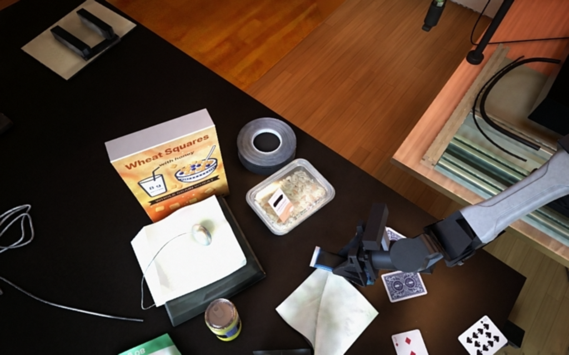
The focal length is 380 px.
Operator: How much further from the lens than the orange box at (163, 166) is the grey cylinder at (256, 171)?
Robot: 23.8 cm farther.
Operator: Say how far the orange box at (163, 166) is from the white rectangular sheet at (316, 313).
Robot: About 44.2 cm.
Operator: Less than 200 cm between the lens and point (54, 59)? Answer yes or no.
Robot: Yes
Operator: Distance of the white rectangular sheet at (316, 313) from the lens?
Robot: Around 80.3 cm.
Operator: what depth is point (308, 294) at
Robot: Roughly 83.3 cm.
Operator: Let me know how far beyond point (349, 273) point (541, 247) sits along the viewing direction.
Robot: The gap is 17.9 cm.
